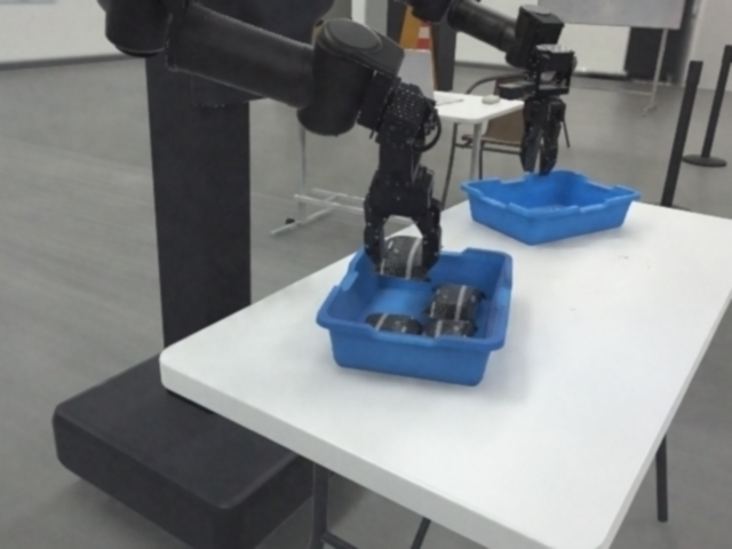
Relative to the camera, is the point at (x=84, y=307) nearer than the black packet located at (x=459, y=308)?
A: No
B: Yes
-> A
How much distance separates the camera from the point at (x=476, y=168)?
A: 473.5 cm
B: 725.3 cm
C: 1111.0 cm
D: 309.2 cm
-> D
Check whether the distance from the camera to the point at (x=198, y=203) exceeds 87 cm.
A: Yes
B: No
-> A
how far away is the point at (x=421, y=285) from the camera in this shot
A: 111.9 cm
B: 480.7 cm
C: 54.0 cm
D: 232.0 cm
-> A
